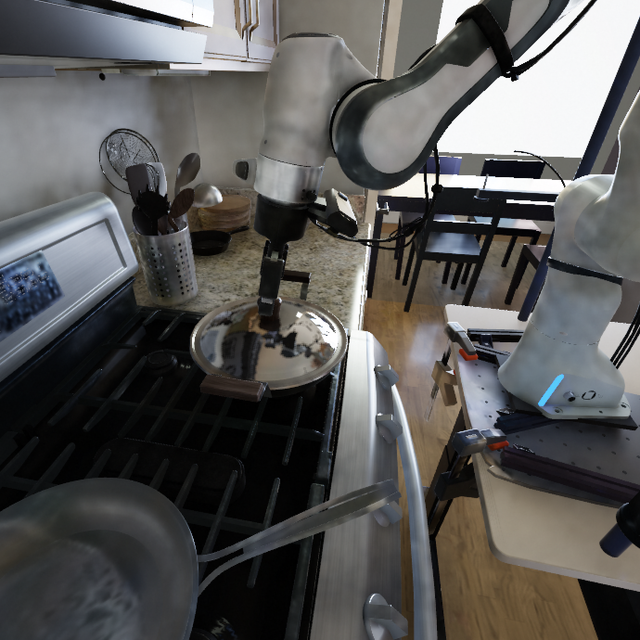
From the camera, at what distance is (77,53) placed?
13.18 inches

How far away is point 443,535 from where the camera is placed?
1.39 meters

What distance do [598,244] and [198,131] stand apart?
1306mm

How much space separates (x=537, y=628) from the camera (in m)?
1.17

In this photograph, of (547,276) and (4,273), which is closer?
(4,273)

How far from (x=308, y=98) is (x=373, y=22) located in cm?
96.7

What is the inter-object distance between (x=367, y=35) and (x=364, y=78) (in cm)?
91.8

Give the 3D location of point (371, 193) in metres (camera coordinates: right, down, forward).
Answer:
(0.184, -0.472, 1.433)

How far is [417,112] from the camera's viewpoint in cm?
37.1

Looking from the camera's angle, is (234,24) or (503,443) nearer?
(503,443)

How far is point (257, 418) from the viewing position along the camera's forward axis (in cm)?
56.7

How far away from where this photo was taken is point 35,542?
15.45 inches

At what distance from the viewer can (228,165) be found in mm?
1414

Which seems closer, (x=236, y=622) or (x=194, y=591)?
(x=194, y=591)

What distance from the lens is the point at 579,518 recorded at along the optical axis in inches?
23.12

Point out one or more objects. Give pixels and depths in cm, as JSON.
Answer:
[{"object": "silver utensil holder", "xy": [173, 291], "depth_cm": 87.8}, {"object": "grate", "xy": [78, 398], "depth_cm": 59.0}]

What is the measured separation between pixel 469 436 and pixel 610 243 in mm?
353

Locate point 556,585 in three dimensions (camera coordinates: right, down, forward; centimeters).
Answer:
(78.0, 88.7, 127.4)
